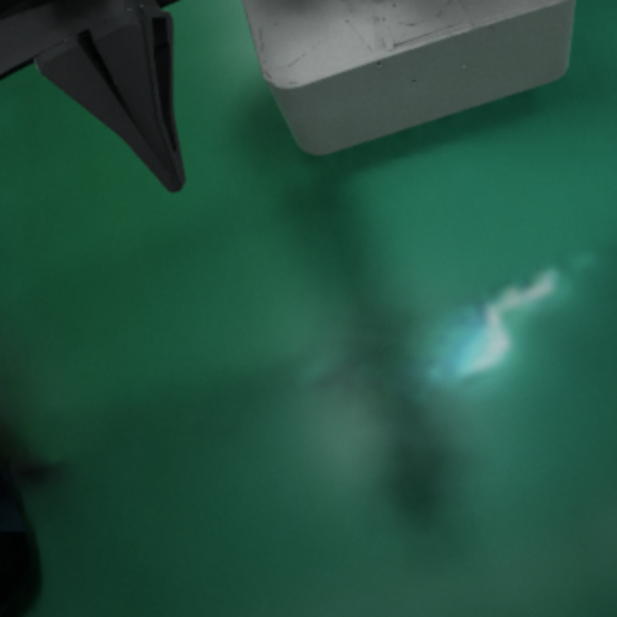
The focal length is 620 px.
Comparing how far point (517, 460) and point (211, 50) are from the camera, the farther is point (211, 50).
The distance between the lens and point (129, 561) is 92.8 centimeters.
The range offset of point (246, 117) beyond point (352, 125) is 19.9 centimeters.
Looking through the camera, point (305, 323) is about 99.0 centimeters away.
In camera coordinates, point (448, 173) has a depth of 100.8 centimeters.
